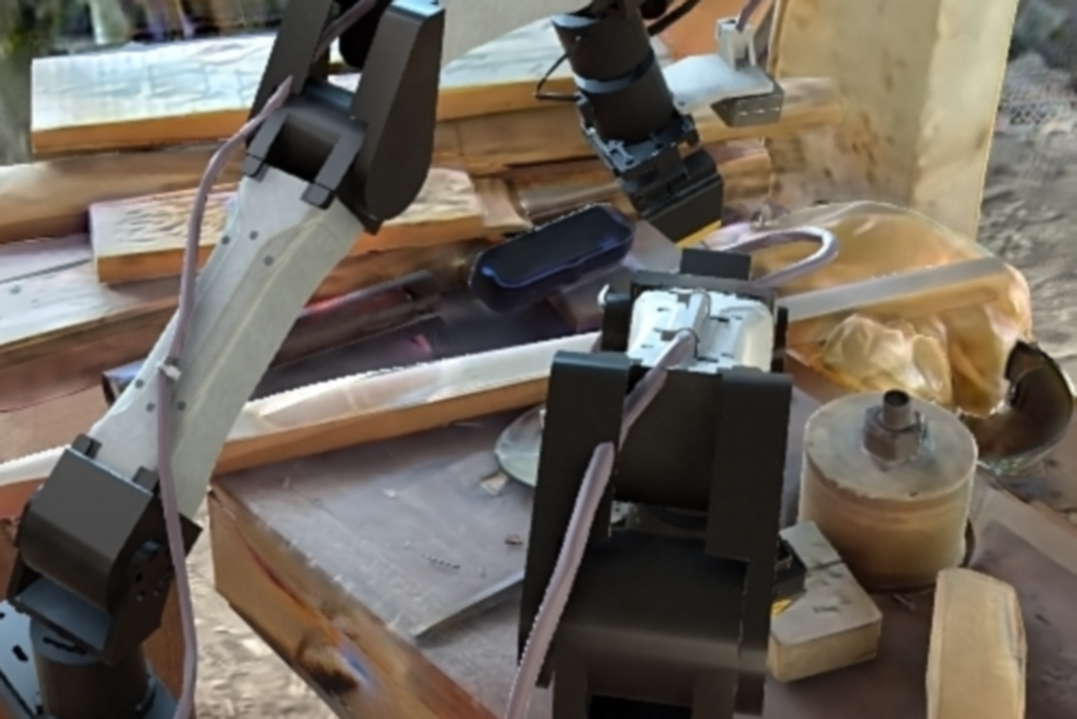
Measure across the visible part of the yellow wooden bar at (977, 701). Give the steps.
Real span: about 5.3 cm
Endpoints: (928, 701), (1024, 701)
Span in pixels = 1024 - 928 = 96 px
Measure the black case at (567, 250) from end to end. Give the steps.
Real span: about 12.7 cm
Endpoints: (473, 291), (634, 222)
Span in pixels = sqrt((634 - 473)^2 + (291 - 222)^2) = 175 px
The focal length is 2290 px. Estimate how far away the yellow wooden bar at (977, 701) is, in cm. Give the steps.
Distance from the camera = focal length * real span / span in pixels = 2290 * 5.3 / 96 = 126.4 cm
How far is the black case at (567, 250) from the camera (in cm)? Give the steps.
Distance from the camera = focal length * real span / span in pixels = 2290 * 12.7 / 175 = 166.2 cm
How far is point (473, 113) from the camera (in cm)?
168.3
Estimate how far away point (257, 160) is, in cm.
130.5
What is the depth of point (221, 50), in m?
1.733
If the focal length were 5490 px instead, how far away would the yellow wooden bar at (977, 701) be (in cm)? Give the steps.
Distance from the camera = focal length * real span / span in pixels = 5490 * 5.3 / 96 = 303.1 cm
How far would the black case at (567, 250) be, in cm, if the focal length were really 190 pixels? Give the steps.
Distance from the camera = focal length * real span / span in pixels = 190 * 12.7 / 175 = 13.8 cm
